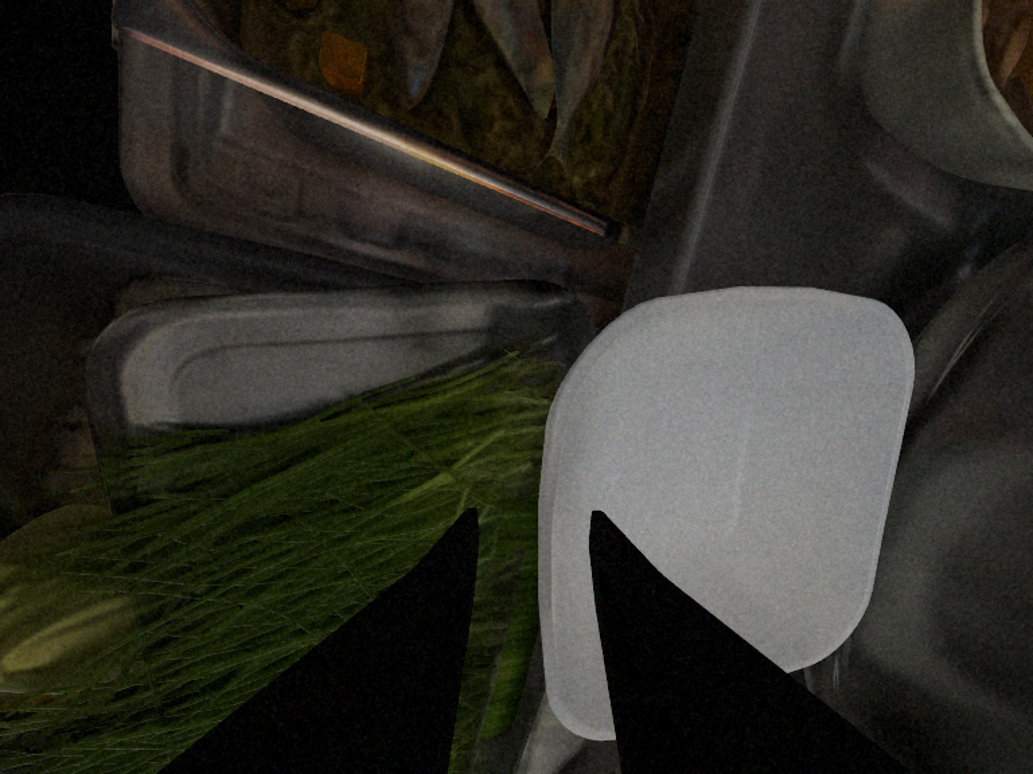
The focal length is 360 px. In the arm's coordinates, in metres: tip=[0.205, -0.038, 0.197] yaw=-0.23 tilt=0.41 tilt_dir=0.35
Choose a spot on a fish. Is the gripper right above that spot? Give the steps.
Fish: pixel (417, 47)
Going straight down, the gripper lands at: (454, 402)
Gap right in the picture ≈ -0.018 m
Gap up in the picture ≈ 0.199 m
Picture right, in the arm's axes = (cos(yaw), sin(yaw)) = (cos(-0.23), sin(-0.23)) = (0.974, -0.228)
Picture up, in the arm's axes = (-sin(yaw), cos(yaw)) = (0.228, 0.974)
Move = gap right × picture right + gap up × picture up = -0.018 × (0.974, -0.228) + 0.199 × (0.228, 0.974) = (0.028, 0.198) m
New position = tip + move = (0.205, -0.038) + (0.028, 0.198) = (0.233, 0.160) m
Length of the move = √(0.028² + 0.198²) = 0.200 m
Lined up (within 0.02 m)? 0.200 ≥ 0.02, so no
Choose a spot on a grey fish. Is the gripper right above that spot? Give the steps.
Grey fish: pixel (588, 51)
Going straight down, the gripper lands at: (454, 402)
Gap right in the picture ≈ 0.069 m
Gap up in the picture ≈ 0.201 m
Picture right, in the arm's axes = (cos(yaw), sin(yaw)) = (cos(-0.23), sin(-0.23)) = (0.974, -0.228)
Picture up, in the arm's axes = (-sin(yaw), cos(yaw)) = (0.228, 0.974)
Move = gap right × picture right + gap up × picture up = 0.069 × (0.974, -0.228) + 0.201 × (0.228, 0.974) = (0.113, 0.180) m
New position = tip + move = (0.205, -0.038) + (0.113, 0.180) = (0.318, 0.142) m
Length of the move = √(0.113² + 0.180²) = 0.213 m
Lined up (within 0.02 m)? 0.213 ≥ 0.02, so no
